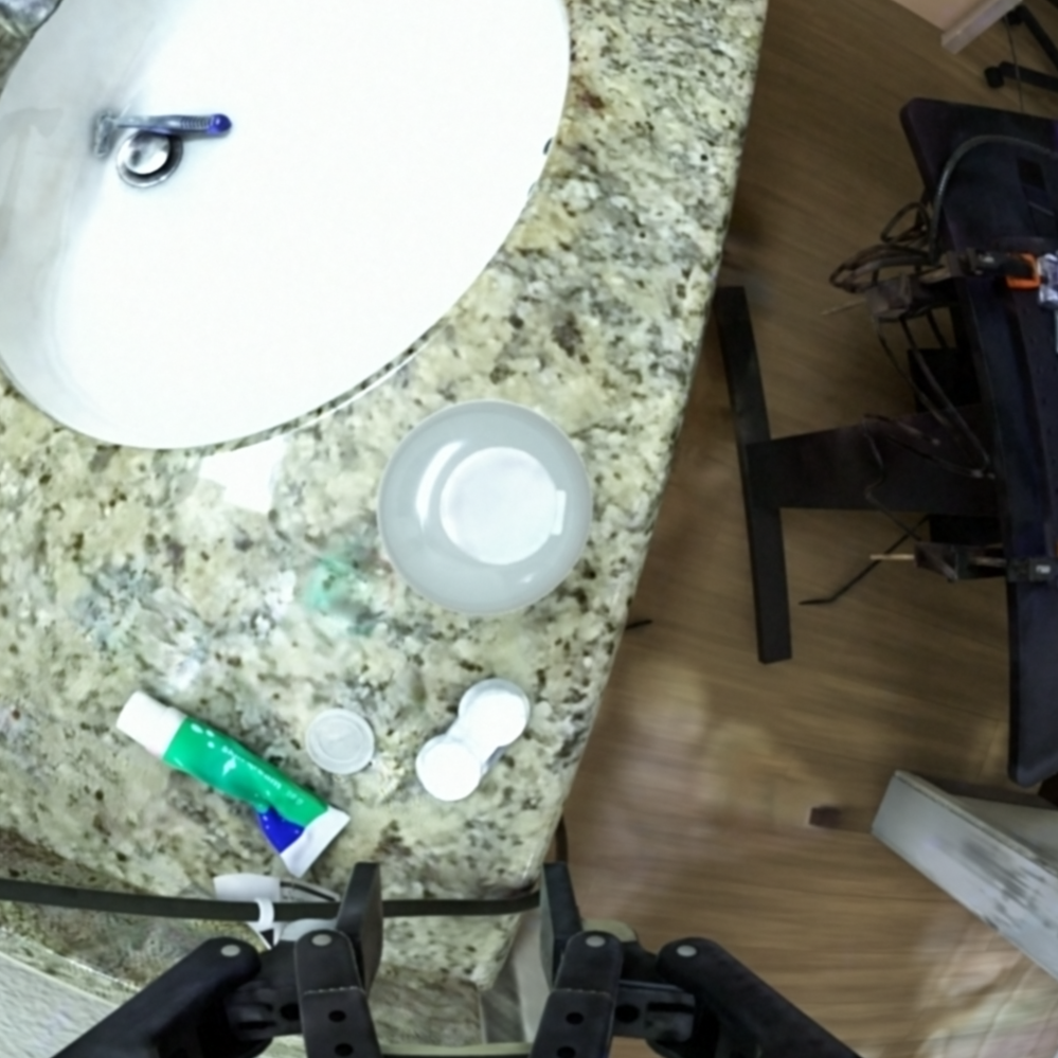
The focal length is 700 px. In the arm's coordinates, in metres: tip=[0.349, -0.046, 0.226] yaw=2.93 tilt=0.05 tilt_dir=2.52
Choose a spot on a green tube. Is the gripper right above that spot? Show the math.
Green tube: pixel (275, 807)
Where the gripper would land: (452, 732)
Gap right in the image ≈ -0.083 m
Gap up in the image ≈ -0.036 m
Image right, in the arm's axes = (cos(yaw), sin(yaw)) = (cos(2.93), sin(2.93)) = (-0.978, 0.210)
Image up, in the arm's axes = (-sin(yaw), cos(yaw)) = (-0.210, -0.978)
Move = gap right * image right + gap up * image up = -0.083 * (-0.978, 0.210) + (-0.036) * (-0.210, -0.978) = (0.089, 0.018) m
Goal = tip + move = (0.349, -0.046) + (0.089, 0.018) = (0.438, -0.028) m
Length of the move = sqrt(0.089^2 + 0.018^2) = 0.091 m
Lined up (within 0.02 m)? 0.091 >= 0.02, so no
